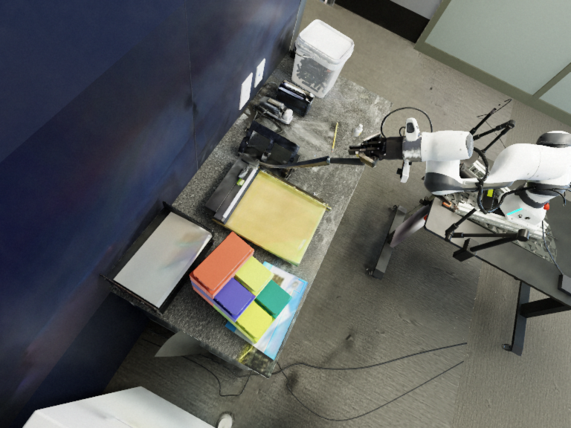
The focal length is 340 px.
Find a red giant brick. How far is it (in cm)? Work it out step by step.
Position in the image: (227, 253)
Endpoints: (200, 287), (243, 240)
Apparent size = √((243 - 200)² + (287 - 240)²) = 64 px
Actual size ≈ 19.5 cm
Distance = focal length × actual size / apparent size = 340 × 19.5 / 64 = 103.6 cm
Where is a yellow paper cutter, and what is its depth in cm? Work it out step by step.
Position in the image: (273, 198)
Endpoints: (238, 158), (323, 213)
Apparent size = √((323 - 238)² + (213 - 158)²) = 101 px
Actual size ≈ 41.9 cm
Distance = focal length × actual size / apparent size = 340 × 41.9 / 101 = 141.0 cm
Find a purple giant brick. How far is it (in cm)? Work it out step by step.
Position in the image: (227, 300)
Endpoints: (212, 303), (234, 277)
Apparent size = √((234 - 212)² + (303 - 277)²) = 34 px
Actual size ≈ 11.4 cm
Distance = focal length × actual size / apparent size = 340 × 11.4 / 34 = 114.0 cm
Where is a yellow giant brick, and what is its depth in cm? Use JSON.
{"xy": [257, 316], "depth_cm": 111.5}
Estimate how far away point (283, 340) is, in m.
1.184
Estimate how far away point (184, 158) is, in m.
1.199
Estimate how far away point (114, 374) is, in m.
1.758
